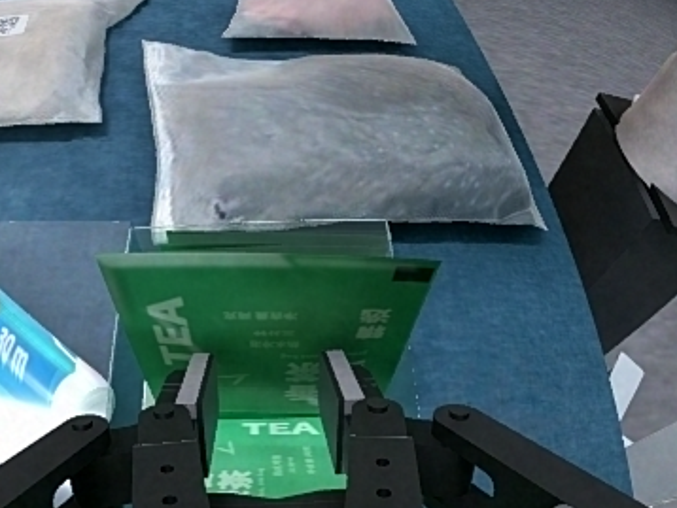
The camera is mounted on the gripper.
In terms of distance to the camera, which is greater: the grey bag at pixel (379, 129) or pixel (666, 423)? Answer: pixel (666, 423)
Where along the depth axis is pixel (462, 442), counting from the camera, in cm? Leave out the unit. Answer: 10.0
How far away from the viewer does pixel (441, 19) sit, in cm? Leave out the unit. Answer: 50.5
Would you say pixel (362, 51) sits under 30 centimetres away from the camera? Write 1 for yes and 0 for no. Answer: 0
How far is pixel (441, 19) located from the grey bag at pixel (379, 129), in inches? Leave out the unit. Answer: 11.3
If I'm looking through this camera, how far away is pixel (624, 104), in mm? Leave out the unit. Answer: 456
